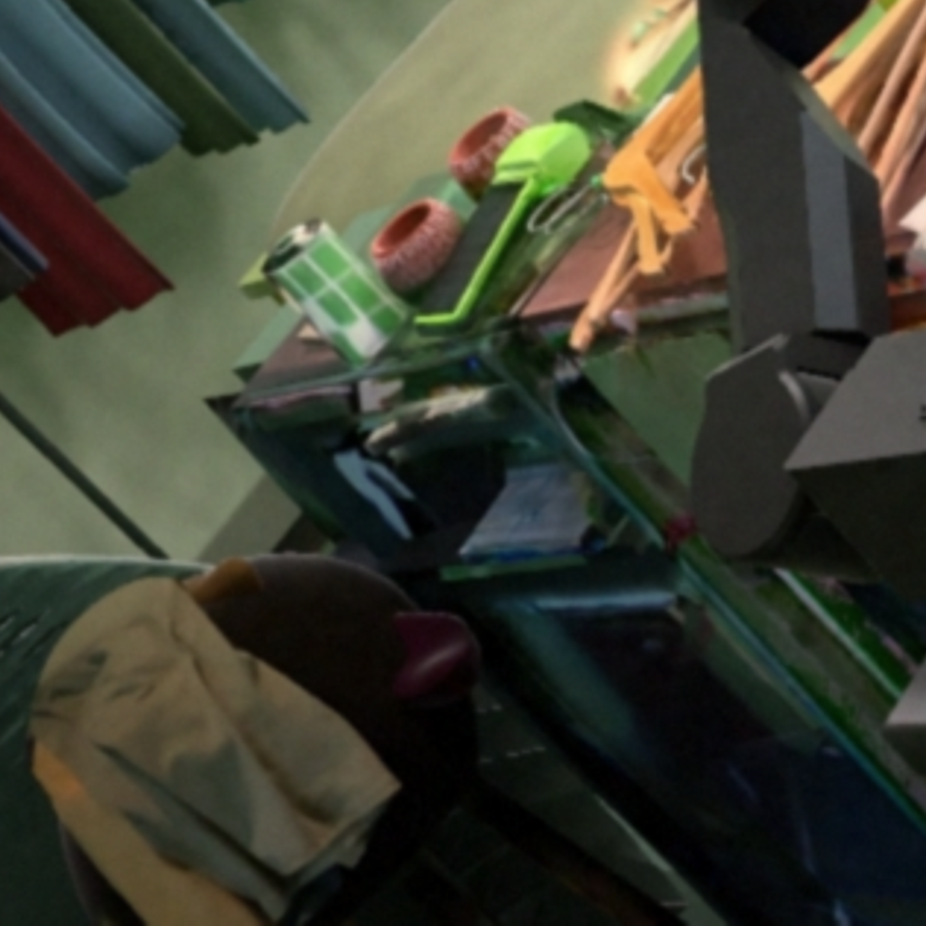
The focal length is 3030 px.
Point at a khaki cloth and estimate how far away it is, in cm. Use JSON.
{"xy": [197, 816], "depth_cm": 297.8}
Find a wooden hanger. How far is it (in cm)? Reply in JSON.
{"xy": [833, 83], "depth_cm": 250.9}
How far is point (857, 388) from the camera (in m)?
1.767
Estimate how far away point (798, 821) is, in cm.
326.6
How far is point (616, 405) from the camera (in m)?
2.769
